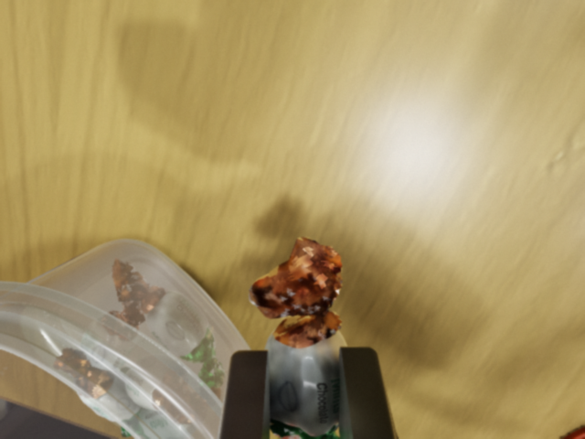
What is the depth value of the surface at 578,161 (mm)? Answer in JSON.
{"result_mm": 136}
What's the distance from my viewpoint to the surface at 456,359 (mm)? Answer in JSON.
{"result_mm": 174}
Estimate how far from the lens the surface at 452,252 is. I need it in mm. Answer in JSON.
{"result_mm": 156}
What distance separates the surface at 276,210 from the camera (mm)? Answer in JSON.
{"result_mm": 161}
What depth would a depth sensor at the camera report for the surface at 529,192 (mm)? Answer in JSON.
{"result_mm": 142}
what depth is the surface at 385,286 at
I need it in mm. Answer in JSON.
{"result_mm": 166}
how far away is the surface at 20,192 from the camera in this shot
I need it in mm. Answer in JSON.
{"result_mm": 176}
